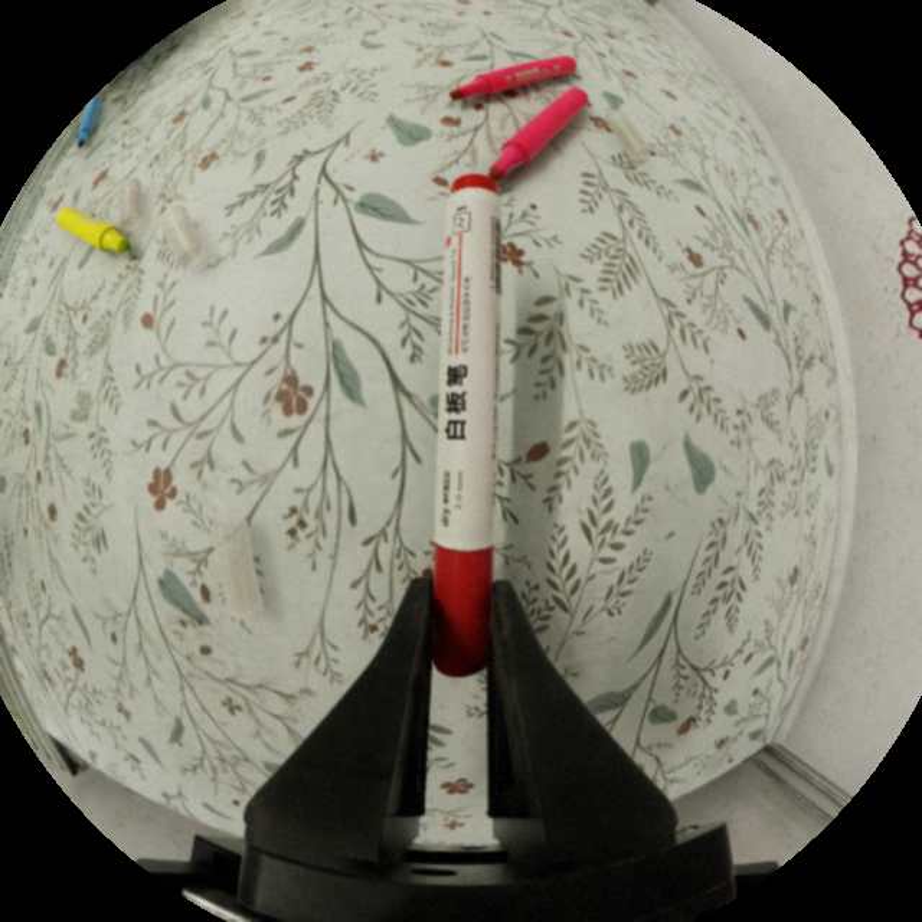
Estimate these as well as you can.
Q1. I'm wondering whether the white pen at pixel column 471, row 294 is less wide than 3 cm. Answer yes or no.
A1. yes

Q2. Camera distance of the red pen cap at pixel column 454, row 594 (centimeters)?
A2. Maybe 8.6 cm.

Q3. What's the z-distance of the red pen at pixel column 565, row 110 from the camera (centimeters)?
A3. I'd estimate 12.2 cm.

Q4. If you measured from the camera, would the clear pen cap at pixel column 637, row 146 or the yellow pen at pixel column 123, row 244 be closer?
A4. The yellow pen is nearer the lens.

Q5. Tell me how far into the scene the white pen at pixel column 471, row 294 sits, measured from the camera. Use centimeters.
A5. I'd say 8.2 cm.

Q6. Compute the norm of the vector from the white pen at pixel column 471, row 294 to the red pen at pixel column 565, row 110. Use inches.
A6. My estimate is 6.6 in.

